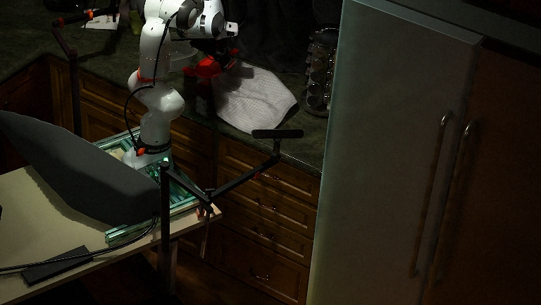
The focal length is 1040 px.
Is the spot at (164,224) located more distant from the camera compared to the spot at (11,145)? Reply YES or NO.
NO
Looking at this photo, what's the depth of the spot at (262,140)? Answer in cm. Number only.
402
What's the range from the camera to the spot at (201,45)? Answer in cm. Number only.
406
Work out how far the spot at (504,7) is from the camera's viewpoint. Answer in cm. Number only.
324
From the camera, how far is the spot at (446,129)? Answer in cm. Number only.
327
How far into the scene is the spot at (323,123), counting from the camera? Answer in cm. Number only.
413
